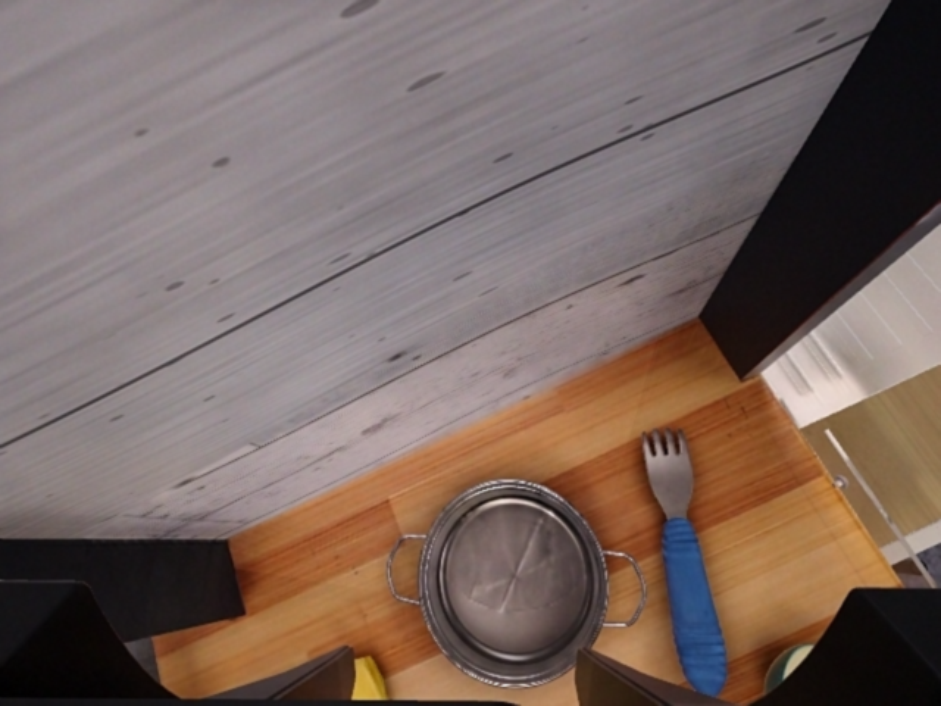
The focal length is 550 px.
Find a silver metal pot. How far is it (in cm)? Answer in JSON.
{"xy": [496, 542], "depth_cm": 32.0}
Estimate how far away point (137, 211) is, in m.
0.106
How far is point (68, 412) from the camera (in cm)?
15.2
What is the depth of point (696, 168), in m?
0.181
